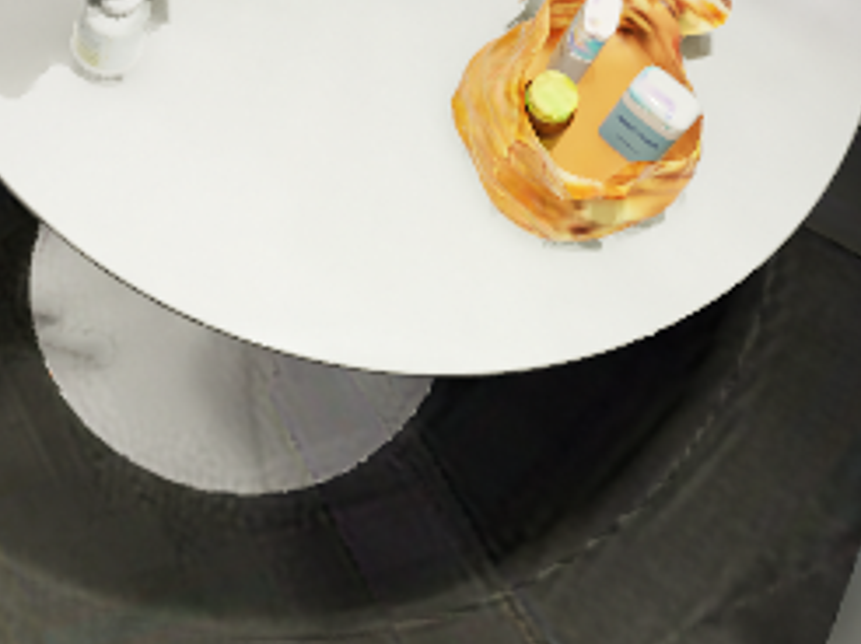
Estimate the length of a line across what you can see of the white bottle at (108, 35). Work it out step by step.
True span ~ 5.5 cm
Endpoints: (74, 30), (143, 41)
Span in pixels = sqrt((143 - 74)**2 + (41 - 30)**2) = 70 px
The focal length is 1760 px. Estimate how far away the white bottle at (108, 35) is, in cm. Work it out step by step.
Distance from the camera = focal length * true span / span in pixels = 1760 * 5.5 / 70 = 138.3 cm
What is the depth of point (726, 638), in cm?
238.6
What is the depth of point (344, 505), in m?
2.399
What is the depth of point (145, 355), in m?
2.445
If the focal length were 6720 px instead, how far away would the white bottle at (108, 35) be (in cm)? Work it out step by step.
Distance from the camera = focal length * true span / span in pixels = 6720 * 5.5 / 70 = 528.0 cm
